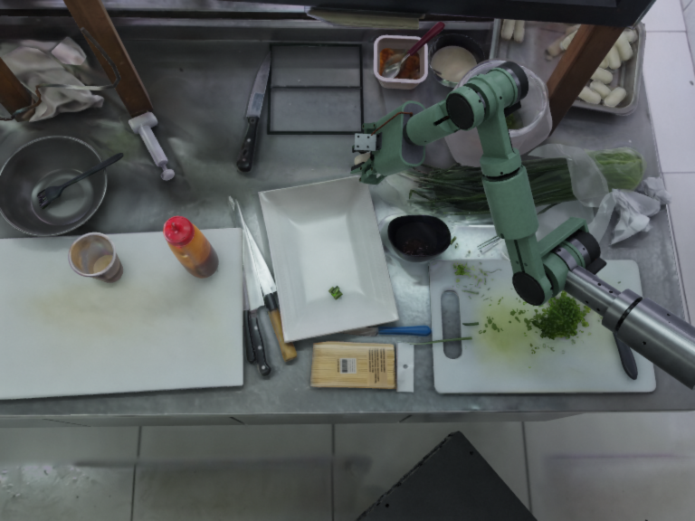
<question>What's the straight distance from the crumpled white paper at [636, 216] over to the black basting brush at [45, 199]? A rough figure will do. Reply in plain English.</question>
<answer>Best guess: 4 feet.</answer>
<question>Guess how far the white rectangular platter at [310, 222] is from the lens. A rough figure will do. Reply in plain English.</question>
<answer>It's roughly 4 feet from the lens.</answer>
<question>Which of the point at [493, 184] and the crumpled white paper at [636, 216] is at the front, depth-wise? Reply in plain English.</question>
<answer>Should be the point at [493, 184].</answer>
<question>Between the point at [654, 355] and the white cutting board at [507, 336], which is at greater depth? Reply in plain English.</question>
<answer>That would be the white cutting board at [507, 336].</answer>
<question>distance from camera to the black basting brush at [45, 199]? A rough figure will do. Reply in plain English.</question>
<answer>Maybe 4 feet.</answer>
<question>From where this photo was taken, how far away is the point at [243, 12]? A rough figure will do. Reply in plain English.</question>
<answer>It's about 4 feet away.</answer>
